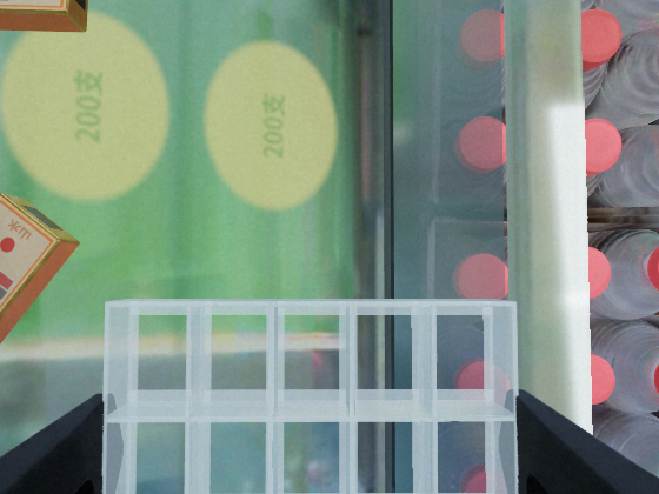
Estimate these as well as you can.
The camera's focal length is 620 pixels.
From where the picture was taken, the clear white tray at (121, 327) is about 4.4 inches away.
Looking through the camera, pixel (658, 427) is about 16.5 inches away.
From the lens, pixel (75, 411) is about 3.9 inches away.
